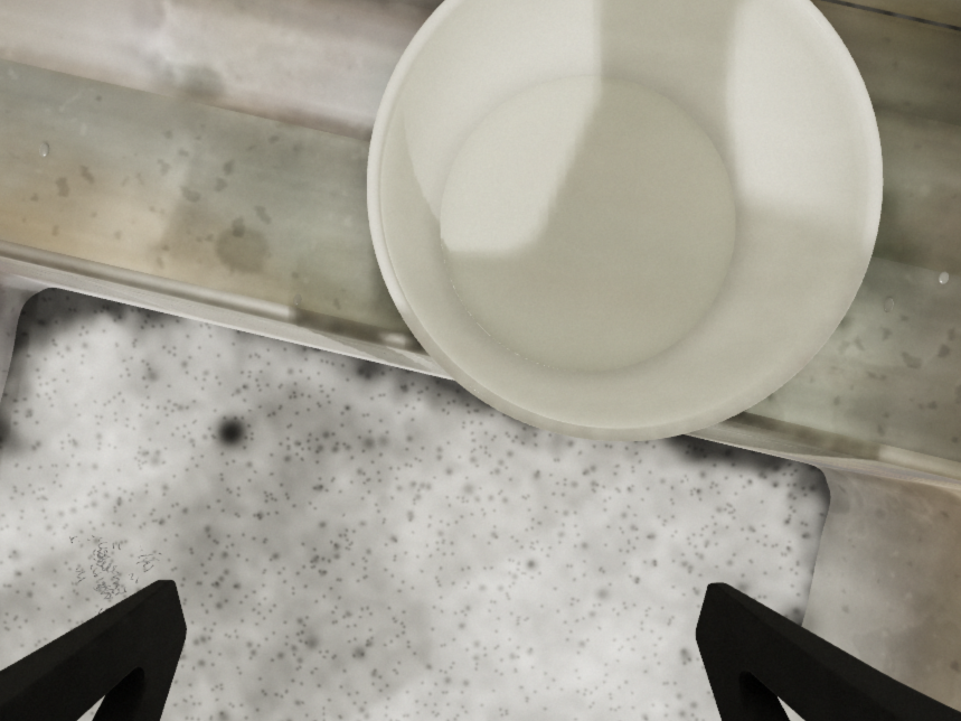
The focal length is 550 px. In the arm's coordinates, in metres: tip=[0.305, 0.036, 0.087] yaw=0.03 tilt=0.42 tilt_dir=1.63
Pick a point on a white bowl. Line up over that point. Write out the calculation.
White bowl: at (536, 200)
Where the gripper would land: (442, 480)
Offset right in the picture ≈ 0.021 m
Offset up in the picture ≈ 0.084 m
Picture right, in the arm's axes = (cos(yaw), sin(yaw)) = (cos(0.03), sin(0.03)) = (1.000, 0.030)
Picture up, in the arm's axes = (-sin(yaw), cos(yaw)) = (-0.030, 1.000)
Move = offset right × picture right + offset up × picture up = 0.021 × (1.000, 0.030) + 0.084 × (-0.030, 1.000) = (0.018, 0.085) m
Target = tip + move = (0.305, 0.036) + (0.018, 0.085) = (0.323, 0.121) m
Distance to move = √(0.018² + 0.085²) = 0.087 m
Already lined up (within 0.02 m)? 0.087 ≥ 0.02, so no
